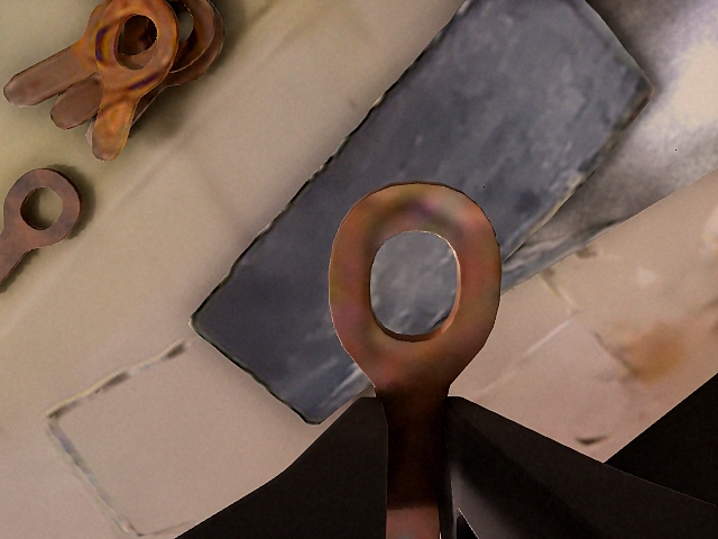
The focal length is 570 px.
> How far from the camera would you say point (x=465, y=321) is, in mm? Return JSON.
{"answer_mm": 66}
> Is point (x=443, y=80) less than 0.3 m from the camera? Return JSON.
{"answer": true}
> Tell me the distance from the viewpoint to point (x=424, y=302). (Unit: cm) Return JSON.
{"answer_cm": 16.6}
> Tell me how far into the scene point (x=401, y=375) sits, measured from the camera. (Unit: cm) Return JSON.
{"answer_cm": 6.8}
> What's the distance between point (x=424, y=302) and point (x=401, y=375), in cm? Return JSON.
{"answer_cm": 9.9}
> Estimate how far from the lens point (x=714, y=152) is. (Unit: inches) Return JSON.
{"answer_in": 6.2}
